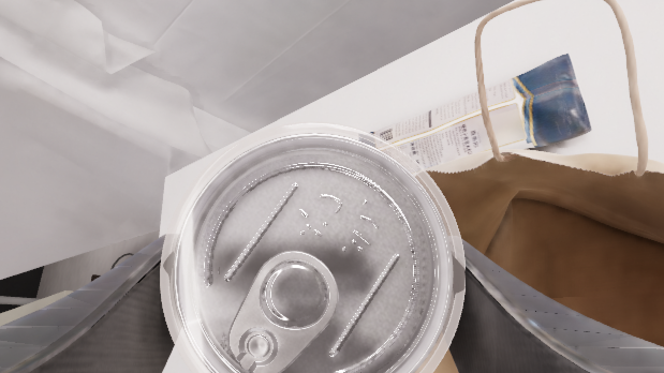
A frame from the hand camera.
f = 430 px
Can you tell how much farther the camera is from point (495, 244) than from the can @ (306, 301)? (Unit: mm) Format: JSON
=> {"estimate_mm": 396}
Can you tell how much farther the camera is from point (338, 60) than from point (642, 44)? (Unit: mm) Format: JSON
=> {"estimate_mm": 707}
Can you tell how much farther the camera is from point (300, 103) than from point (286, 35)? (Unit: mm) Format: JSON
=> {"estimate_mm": 254}
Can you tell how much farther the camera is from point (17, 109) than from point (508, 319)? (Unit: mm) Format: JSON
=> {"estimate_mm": 826}
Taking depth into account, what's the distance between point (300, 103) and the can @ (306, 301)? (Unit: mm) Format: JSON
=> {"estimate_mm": 1265}
